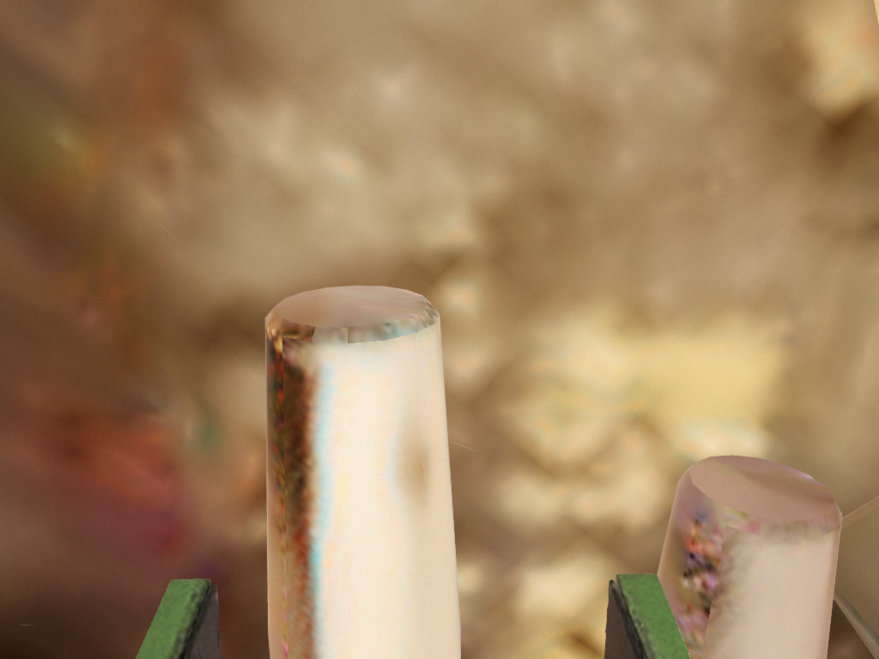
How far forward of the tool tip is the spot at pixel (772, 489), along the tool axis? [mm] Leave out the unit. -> 23
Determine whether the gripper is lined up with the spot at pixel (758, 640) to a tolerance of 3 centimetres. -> nope
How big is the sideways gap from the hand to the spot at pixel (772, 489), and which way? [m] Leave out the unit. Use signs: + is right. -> +0.077
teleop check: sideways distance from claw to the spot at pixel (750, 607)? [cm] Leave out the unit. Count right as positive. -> +6.9
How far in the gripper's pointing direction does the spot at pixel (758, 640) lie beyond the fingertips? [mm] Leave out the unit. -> 6
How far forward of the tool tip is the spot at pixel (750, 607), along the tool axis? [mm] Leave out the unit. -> 7
